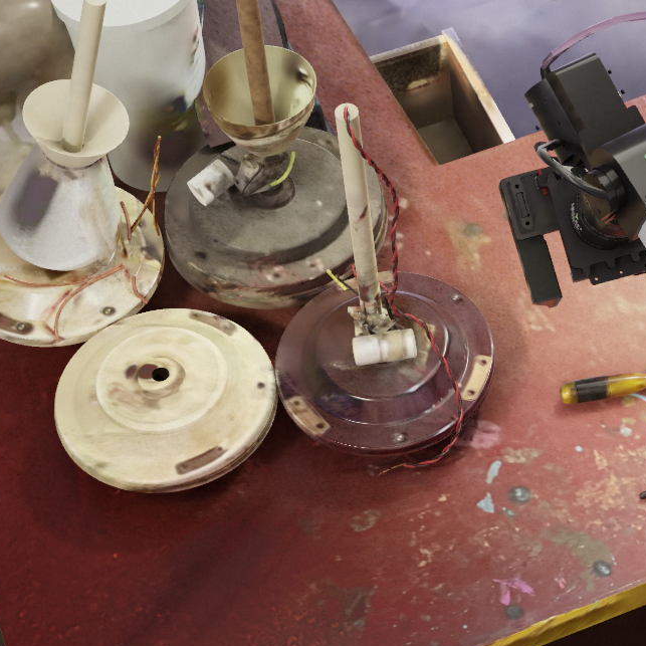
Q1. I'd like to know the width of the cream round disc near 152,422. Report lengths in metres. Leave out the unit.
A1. 0.21

